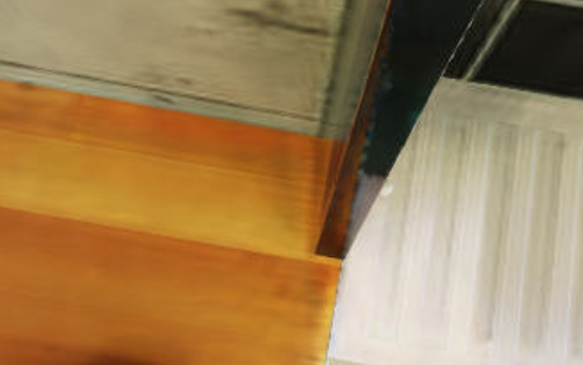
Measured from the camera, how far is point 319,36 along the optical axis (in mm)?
159

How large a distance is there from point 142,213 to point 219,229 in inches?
1.15

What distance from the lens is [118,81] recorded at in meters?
0.203

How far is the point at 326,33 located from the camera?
15.7 centimetres

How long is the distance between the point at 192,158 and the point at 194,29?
5.7 cm

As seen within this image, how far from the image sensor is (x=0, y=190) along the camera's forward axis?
0.203 meters

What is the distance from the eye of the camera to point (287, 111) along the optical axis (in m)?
0.201

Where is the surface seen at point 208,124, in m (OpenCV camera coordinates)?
(-0.033, -0.021, 0.216)

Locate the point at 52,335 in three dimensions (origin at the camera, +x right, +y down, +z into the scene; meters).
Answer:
(-0.085, 0.055, 0.184)

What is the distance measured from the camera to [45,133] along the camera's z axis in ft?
0.694

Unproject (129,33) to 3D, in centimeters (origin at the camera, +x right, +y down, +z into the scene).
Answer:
(-5.0, -4.4, 17.4)

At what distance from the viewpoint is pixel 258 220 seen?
0.665 ft

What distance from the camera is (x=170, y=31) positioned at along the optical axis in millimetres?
169

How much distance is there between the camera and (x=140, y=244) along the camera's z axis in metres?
0.198
